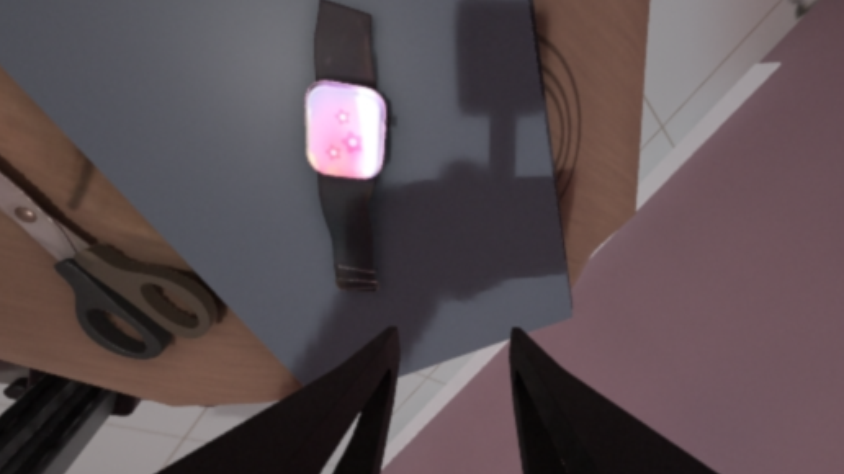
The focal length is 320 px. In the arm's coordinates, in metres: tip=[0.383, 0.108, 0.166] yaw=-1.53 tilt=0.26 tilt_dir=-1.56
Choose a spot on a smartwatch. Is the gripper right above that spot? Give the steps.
Smartwatch: pixel (357, 144)
Going straight down, the gripper lands at: (417, 231)
Gap right in the picture ≈ -0.028 m
Gap up in the picture ≈ 0.054 m
Picture right, in the arm's axes = (cos(yaw), sin(yaw)) = (cos(-1.53), sin(-1.53)) = (0.041, -0.999)
Picture up, in the arm's axes = (-sin(yaw), cos(yaw)) = (0.999, 0.041)
Move = gap right × picture right + gap up × picture up = -0.028 × (0.041, -0.999) + 0.054 × (0.999, 0.041) = (0.053, 0.030) m
Goal = tip + move = (0.383, 0.108) + (0.053, 0.030) = (0.436, 0.138) m
Length of the move = √(0.053² + 0.030²) = 0.061 m
Lined up (within 0.02 m)? 0.061 ≥ 0.02, so no
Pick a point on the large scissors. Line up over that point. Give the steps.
Large scissors: pixel (108, 286)
Going straight down, the gripper lands at: (417, 231)
Gap right in the picture ≈ -0.190 m
Gap up in the picture ≈ -0.032 m
Picture right, in the arm's axes = (cos(yaw), sin(yaw)) = (cos(-1.53), sin(-1.53)) = (0.041, -0.999)
Picture up, in the arm's axes = (-sin(yaw), cos(yaw)) = (0.999, 0.041)
Move = gap right × picture right + gap up × picture up = -0.190 × (0.041, -0.999) + (-0.032) × (0.999, 0.041) = (-0.040, 0.188) m
Goal = tip + move = (0.383, 0.108) + (-0.040, 0.188) = (0.343, 0.296) m
Length of the move = √((-0.040)² + 0.188²) = 0.192 m
Lined up already (within 0.02 m)? 0.192 ≥ 0.02, so no
